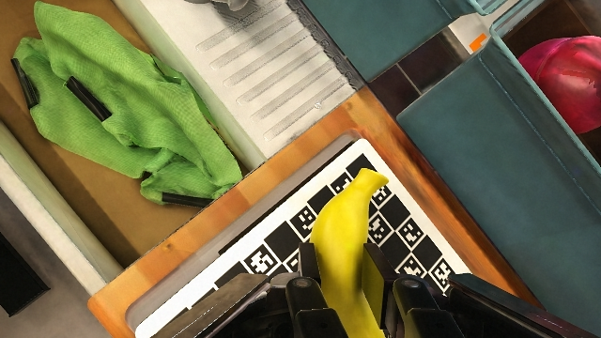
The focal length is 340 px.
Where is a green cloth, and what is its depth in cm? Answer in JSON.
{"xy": [149, 125], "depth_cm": 33.0}
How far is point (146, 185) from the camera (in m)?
0.318
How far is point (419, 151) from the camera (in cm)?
32.0
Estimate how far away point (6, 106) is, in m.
0.310
